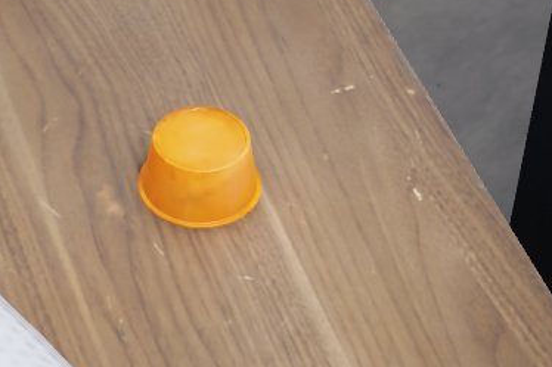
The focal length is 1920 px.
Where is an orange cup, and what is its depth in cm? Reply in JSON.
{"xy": [195, 171], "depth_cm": 93.1}
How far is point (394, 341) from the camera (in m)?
0.90
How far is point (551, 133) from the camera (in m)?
1.22
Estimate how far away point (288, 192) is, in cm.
96.8
